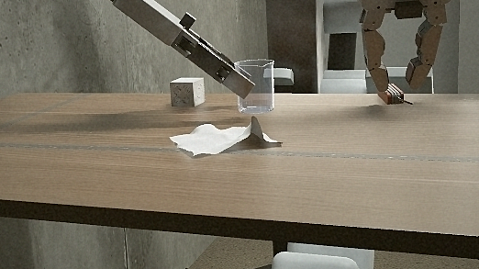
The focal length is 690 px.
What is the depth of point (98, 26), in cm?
214.9
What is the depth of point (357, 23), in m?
1.71
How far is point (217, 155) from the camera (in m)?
1.04
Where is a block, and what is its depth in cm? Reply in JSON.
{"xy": [192, 94], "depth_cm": 140.3}
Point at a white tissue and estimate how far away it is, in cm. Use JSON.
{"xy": [202, 135], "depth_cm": 113.2}
